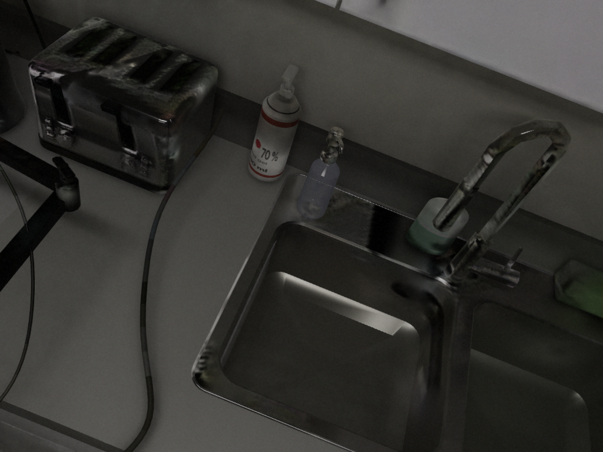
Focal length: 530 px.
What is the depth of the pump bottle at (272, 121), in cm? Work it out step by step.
Physical span ≈ 7.1 cm
Endpoints: (259, 118), (296, 127)
Span in pixels = √((296 − 259)² + (127 − 118)²) = 38 px
Distance = focal length × physical span / span in pixels = 530 × 7.1 / 38 = 99.0 cm
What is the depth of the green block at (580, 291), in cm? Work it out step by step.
Physical span ≈ 8.5 cm
Endpoints: (574, 307), (590, 267)
Span in pixels = √((590 − 574)² + (307 − 267)²) = 43 px
Distance = focal length × physical span / span in pixels = 530 × 8.5 / 43 = 104.8 cm
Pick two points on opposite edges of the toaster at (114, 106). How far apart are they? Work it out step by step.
Physical span ≈ 26.3 cm
Endpoints: (91, 167), (143, 35)
Span in pixels = √((143 − 91)² + (167 − 35)²) = 142 px
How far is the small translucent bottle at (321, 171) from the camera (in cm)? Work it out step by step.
Physical span ≈ 5.4 cm
Endpoints: (310, 167), (337, 178)
Span in pixels = √((337 − 310)² + (178 − 167)²) = 29 px
Distance = focal length × physical span / span in pixels = 530 × 5.4 / 29 = 98.7 cm
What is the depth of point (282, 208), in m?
1.039
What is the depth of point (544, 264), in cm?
110.9
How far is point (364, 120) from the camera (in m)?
1.018
